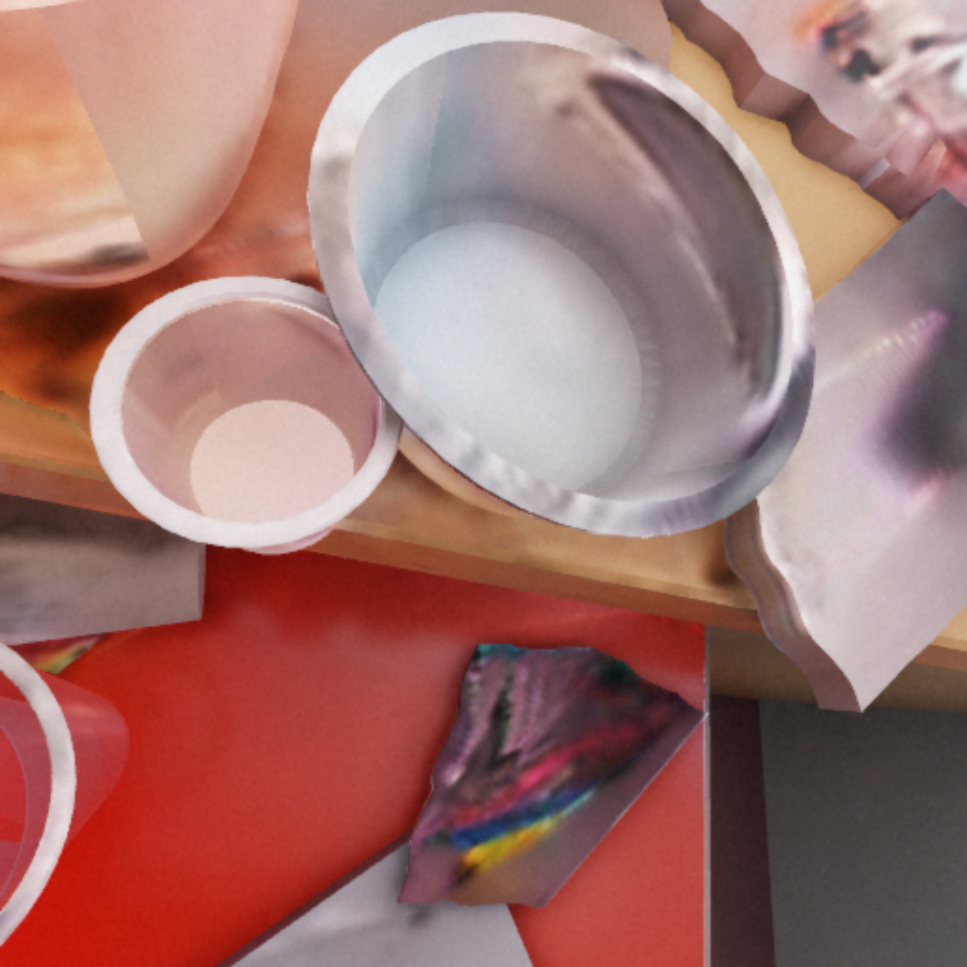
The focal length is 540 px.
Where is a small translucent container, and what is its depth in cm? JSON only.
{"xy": [238, 416], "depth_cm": 14.8}
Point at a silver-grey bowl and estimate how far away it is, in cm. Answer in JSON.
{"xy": [595, 369], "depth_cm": 18.0}
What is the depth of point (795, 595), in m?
0.163
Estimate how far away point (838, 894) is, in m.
0.928
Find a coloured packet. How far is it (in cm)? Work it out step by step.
Location: (590, 756)
Opposite edges: (517, 903), (599, 651)
Size in pixels = sqrt((599 - 517)**2 + (903 - 651)**2) = 265 px
Physical size ~ 12.5 cm
Distance = focal length * physical size / size in pixels = 540 * 12.5 / 265 = 25.5 cm
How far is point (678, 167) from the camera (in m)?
0.156
